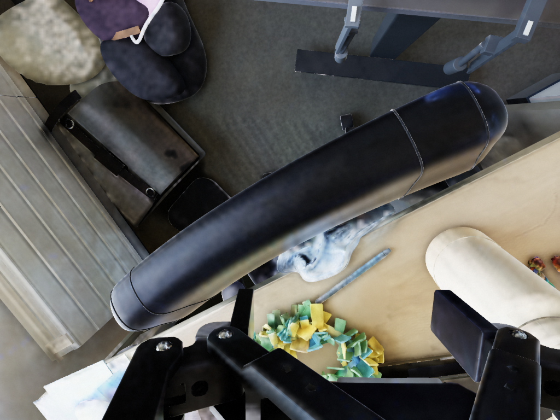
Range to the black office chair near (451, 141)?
The depth of the black office chair near (451, 141) is 30.0 centimetres.

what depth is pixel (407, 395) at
Measured from the camera, pixel (407, 395) is 8.6 centimetres away.

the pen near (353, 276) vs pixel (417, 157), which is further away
In this photo, of the pen near (353, 276) and pixel (417, 157), the more distant one is the pen near (353, 276).

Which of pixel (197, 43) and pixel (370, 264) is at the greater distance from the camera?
Given pixel (197, 43) and pixel (370, 264), the farther one from the lens is pixel (197, 43).

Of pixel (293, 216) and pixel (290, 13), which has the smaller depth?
In the comparison between pixel (293, 216) and pixel (290, 13), the closer to the camera is pixel (293, 216).

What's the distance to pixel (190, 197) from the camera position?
In camera coordinates, pixel (190, 197) has a depth of 125.3 centimetres.

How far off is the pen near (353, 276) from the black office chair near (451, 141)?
The real-world distance between the black office chair near (451, 141) and the pen near (353, 276) is approximately 26.2 centimetres.

